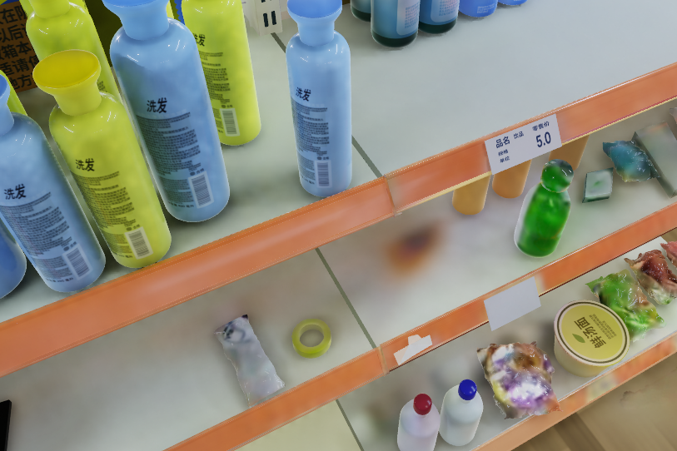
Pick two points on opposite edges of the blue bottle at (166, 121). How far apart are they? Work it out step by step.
Actual span ≈ 6.0 cm
Opposite edges: (136, 132), (212, 107)
Span in pixels = √((212 - 136)² + (132 - 107)²) = 80 px
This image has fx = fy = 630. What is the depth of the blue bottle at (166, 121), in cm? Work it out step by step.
Depth = focal length × actual span / span in pixels = 630 × 6.0 / 80 = 47.2 cm
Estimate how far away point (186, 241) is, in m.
0.54
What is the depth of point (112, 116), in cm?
42.2
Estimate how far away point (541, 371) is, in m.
1.24
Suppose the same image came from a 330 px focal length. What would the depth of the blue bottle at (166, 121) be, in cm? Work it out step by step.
Depth = focal length × actual span / span in pixels = 330 × 6.0 / 80 = 24.8 cm
